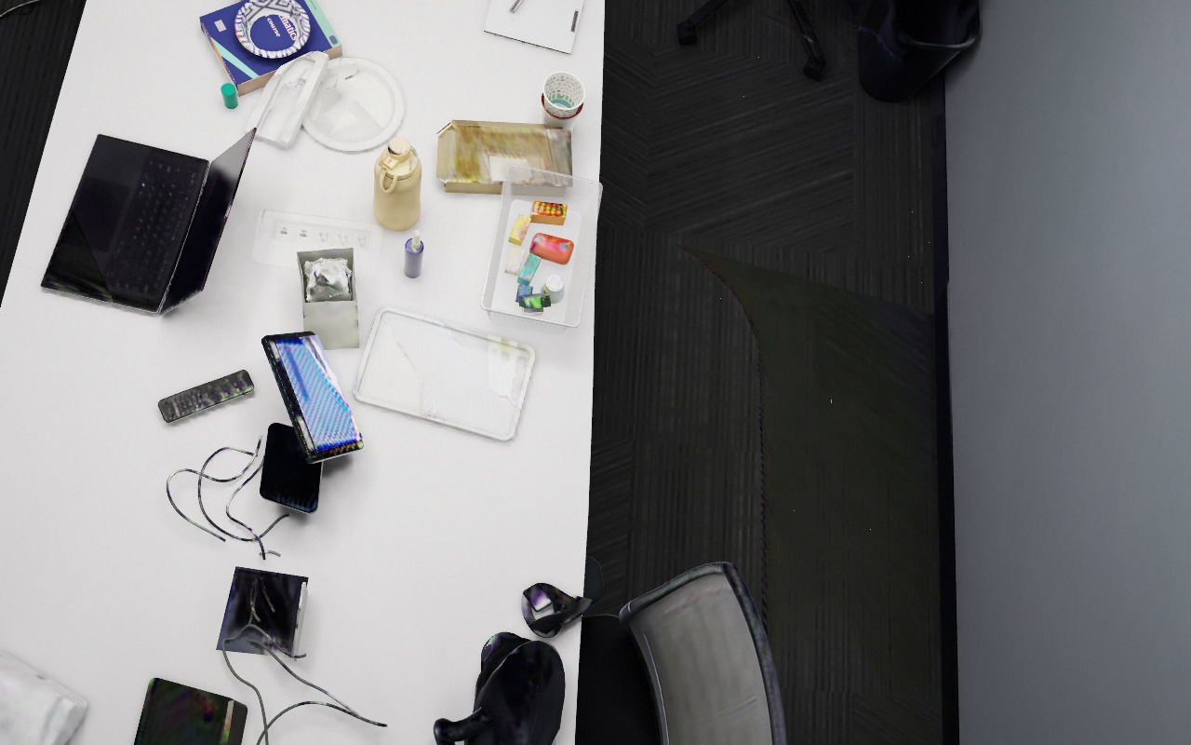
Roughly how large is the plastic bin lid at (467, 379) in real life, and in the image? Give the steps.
Actual span ≈ 33.2 cm
Edges: (363, 351), (525, 396)
Span in the image = √((525 - 363)² + (396 - 351)²) = 168 px
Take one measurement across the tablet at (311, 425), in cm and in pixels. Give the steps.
Actual span ≈ 35.5 cm
Edges: (311, 513), (313, 332)
Span in the image = √((313 - 311)² + (513 - 332)²) = 181 px
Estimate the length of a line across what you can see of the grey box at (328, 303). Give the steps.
Actual span ≈ 20.2 cm
Edges: (324, 249), (332, 349)
Span in the image = √((332 - 324)² + (349 - 249)²) = 100 px
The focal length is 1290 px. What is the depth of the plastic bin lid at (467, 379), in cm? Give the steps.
Depth = focal length × actual span / span in the image = 1290 × 33.2 / 168 = 254.9 cm
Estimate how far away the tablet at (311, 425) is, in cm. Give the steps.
Depth = focal length × actual span / span in the image = 1290 × 35.5 / 181 = 253.0 cm
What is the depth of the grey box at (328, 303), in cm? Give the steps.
Depth = focal length × actual span / span in the image = 1290 × 20.2 / 100 = 260.6 cm
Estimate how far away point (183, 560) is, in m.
2.38
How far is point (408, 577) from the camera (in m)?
2.43
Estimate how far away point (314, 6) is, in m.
2.74
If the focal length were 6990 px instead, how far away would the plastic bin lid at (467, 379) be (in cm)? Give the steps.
Depth = focal length × actual span / span in the image = 6990 × 33.2 / 168 = 1381.4 cm
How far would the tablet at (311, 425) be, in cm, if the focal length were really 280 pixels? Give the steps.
Depth = focal length × actual span / span in the image = 280 × 35.5 / 181 = 54.9 cm
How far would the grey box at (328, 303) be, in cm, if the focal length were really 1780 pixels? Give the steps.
Depth = focal length × actual span / span in the image = 1780 × 20.2 / 100 = 359.6 cm
